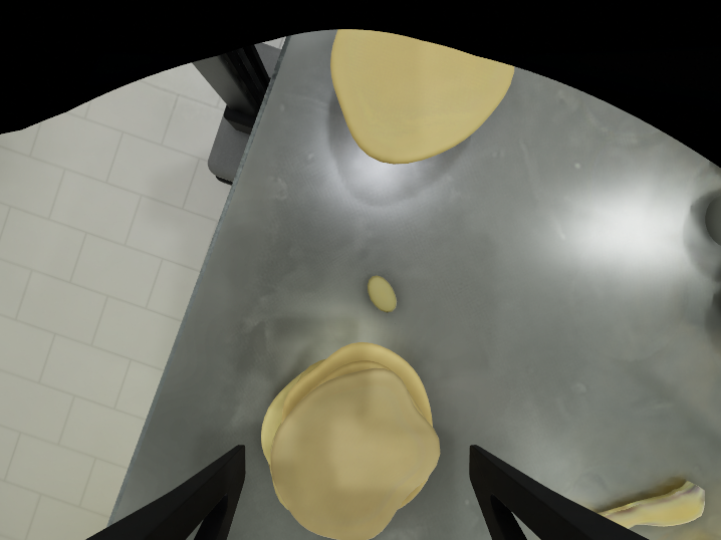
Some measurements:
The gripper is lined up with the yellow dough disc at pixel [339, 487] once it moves 1 cm left and 2 cm down.
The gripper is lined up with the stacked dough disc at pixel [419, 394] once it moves 3 cm right and 2 cm up.
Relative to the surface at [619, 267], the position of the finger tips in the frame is lower.
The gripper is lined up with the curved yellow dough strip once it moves 17 cm right and 5 cm down.
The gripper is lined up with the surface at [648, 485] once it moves 16 cm right and 5 cm down.
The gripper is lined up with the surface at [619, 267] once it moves 14 cm right and 7 cm up.
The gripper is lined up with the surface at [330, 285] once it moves 1 cm left and 6 cm up.
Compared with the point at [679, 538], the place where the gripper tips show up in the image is higher.
